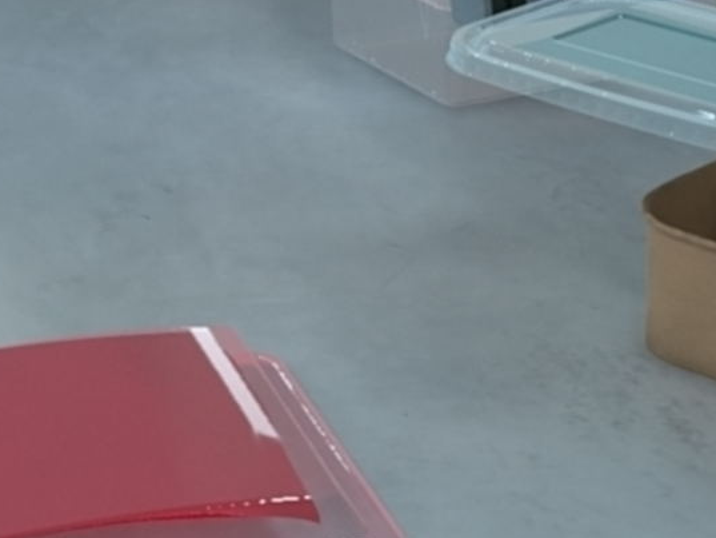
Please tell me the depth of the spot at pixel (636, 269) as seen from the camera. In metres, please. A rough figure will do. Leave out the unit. 0.95
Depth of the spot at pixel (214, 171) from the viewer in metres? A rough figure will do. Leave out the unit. 1.04
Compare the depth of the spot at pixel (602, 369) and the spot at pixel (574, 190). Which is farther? spot at pixel (574, 190)
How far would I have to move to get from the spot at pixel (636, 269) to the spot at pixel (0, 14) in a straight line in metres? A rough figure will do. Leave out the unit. 0.45
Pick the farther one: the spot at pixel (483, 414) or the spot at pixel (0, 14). spot at pixel (0, 14)
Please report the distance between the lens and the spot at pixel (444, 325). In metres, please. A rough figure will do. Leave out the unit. 0.90
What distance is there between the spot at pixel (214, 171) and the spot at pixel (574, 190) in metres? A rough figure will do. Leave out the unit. 0.17
